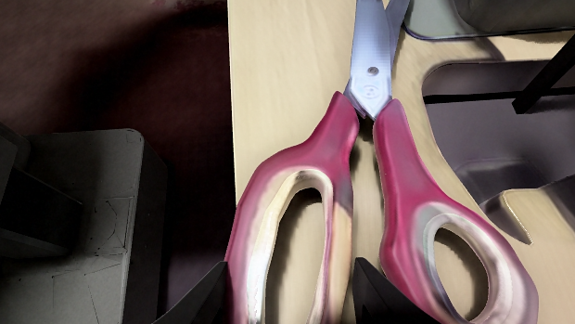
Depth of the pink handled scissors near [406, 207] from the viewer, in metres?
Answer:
Approximately 0.116 m.
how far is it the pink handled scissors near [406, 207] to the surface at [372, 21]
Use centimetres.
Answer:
~9.7 cm
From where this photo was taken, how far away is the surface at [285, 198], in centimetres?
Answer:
The depth is 11.8 cm.
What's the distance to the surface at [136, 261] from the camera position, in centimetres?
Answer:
About 72.2 cm from the camera.
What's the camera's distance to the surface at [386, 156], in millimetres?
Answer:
Somewhere near 125 mm.
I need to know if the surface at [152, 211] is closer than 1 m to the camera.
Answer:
Yes
